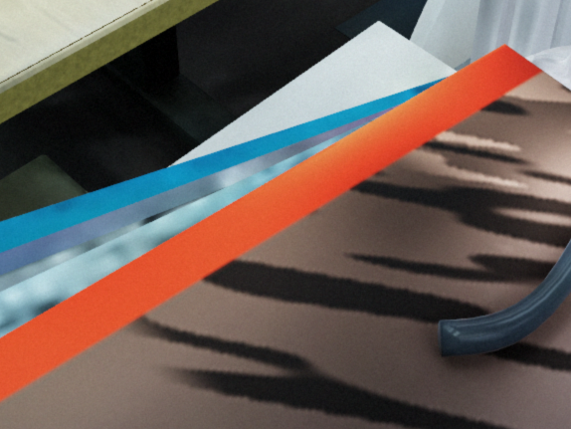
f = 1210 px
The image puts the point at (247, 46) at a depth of 1.7 m.
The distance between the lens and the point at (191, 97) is 1.6 m.
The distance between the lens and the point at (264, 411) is 0.3 m.
